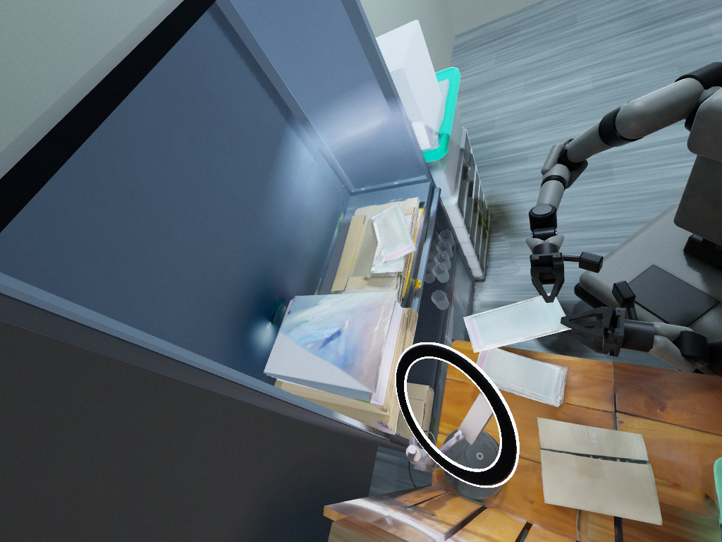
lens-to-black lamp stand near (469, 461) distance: 86.2 cm
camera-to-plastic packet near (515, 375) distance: 89.7 cm
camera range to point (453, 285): 127.6 cm
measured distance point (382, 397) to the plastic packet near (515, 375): 43.0 cm
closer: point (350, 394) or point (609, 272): point (350, 394)
